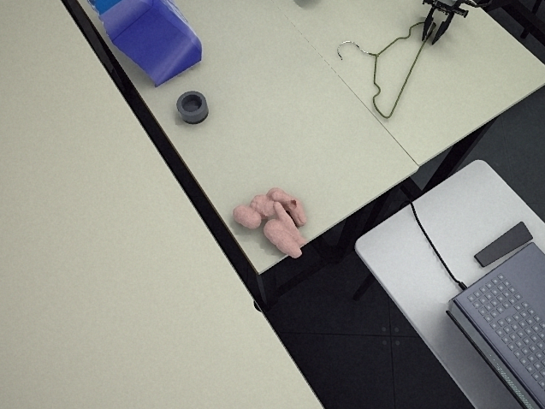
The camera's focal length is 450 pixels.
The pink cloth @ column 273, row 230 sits 84 cm from the camera.
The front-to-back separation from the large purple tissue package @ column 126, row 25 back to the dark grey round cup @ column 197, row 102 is 13 cm.
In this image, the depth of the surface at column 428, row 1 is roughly 104 cm.
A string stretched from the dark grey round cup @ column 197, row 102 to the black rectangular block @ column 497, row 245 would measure 75 cm.
